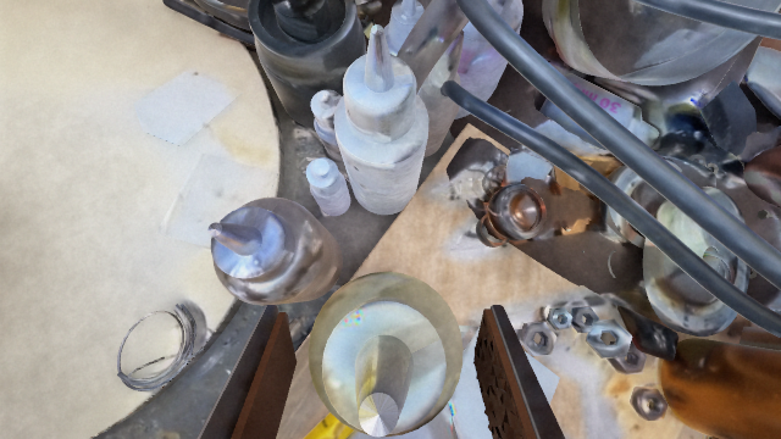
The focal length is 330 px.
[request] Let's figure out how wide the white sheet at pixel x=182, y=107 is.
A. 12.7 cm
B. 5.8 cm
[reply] B. 5.8 cm
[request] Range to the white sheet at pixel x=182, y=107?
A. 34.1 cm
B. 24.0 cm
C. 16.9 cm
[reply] B. 24.0 cm
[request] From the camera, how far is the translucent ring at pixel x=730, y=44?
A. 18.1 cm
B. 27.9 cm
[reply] A. 18.1 cm
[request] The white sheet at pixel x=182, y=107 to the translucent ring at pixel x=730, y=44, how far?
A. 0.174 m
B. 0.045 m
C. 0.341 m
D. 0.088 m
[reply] C. 0.341 m
